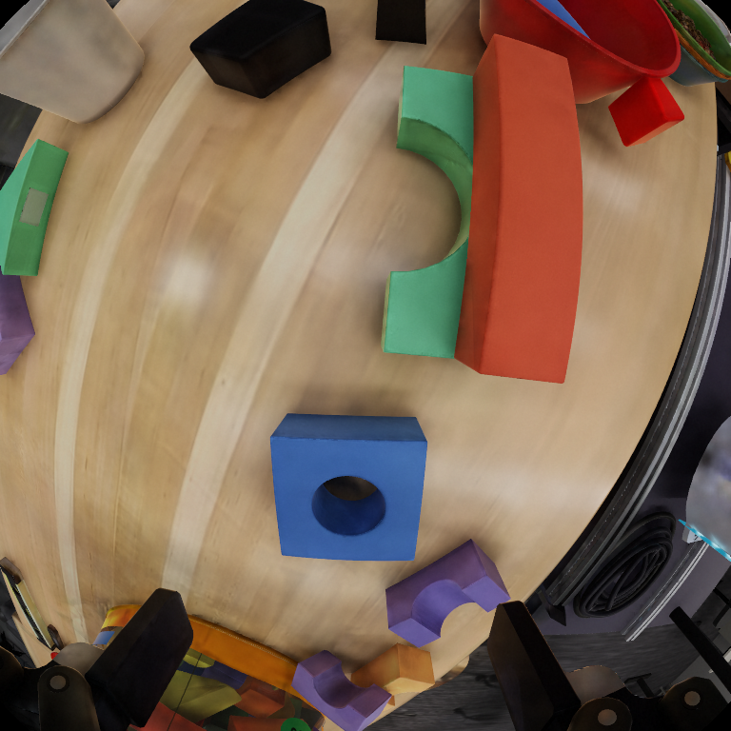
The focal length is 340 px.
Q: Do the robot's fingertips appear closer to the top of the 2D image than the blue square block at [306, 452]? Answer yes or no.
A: No.
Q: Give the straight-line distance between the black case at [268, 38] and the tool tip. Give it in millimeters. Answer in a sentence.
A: Distance is 246 millimeters.
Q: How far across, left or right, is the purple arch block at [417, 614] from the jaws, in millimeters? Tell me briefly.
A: 43 millimeters to the right, more or less.
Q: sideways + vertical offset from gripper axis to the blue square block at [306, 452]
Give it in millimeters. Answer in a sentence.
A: The in-plane displacement from the gripper axis to the blue square block at [306, 452] amounts to 20 millimeters to the left and 23 millimeters up.
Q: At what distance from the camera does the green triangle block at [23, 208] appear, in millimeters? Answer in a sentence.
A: It's 141 millimeters away.
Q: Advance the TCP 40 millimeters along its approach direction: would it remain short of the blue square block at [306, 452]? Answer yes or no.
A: yes
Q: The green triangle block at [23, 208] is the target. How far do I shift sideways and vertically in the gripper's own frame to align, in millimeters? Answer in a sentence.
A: To line the gripper up with the green triangle block at [23, 208] in its own frame, it should move 243 millimeters to the left and 180 millimeters up.
